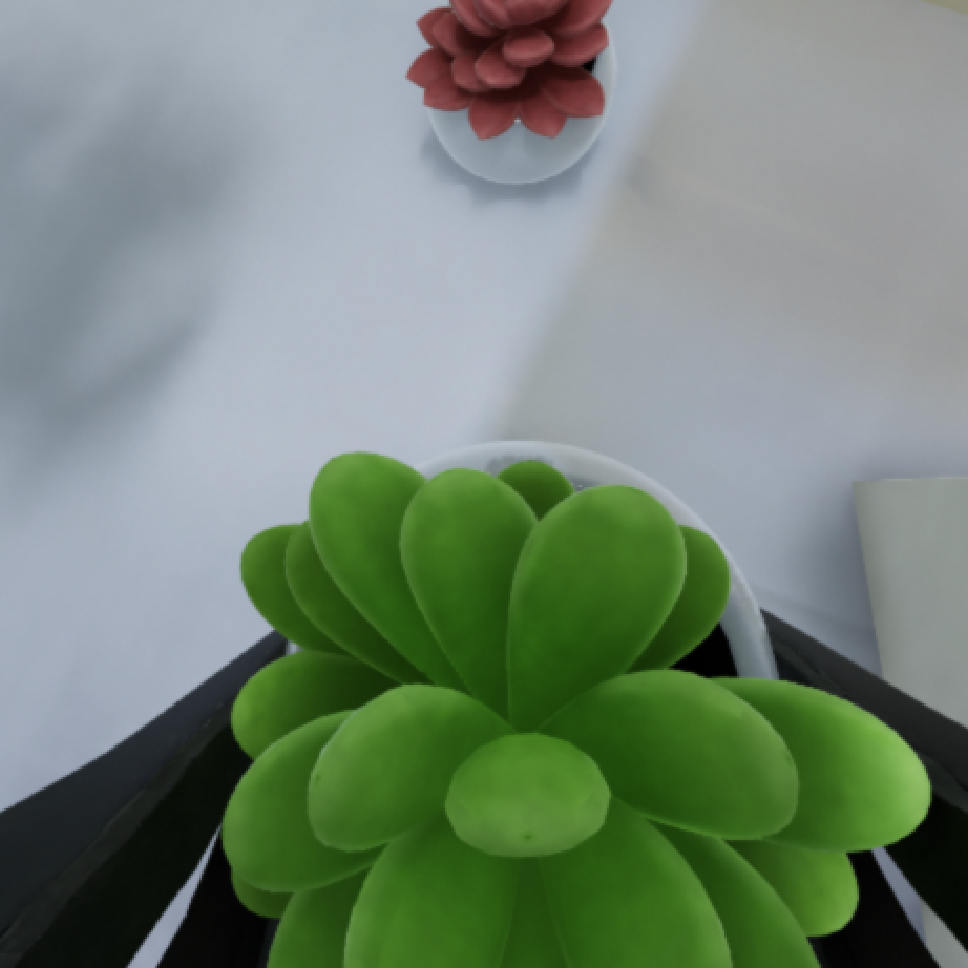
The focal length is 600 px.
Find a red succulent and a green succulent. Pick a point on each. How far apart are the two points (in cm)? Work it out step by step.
Red succulent: at (507, 118), depth ~ 17.9 cm
Green succulent: at (525, 727), depth ~ 5.4 cm
Gap across the image ~ 11.6 cm
Depth gap = 17.9 - 5.4 = 12.5 cm
Straight-line distance = sqrt(gap across the image**2 + depth gap**2) = sqrt(11.6**2 + 12.5**2) = 17.1 cm
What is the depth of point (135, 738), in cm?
6.1
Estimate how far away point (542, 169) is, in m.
0.202
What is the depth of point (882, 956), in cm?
6.4
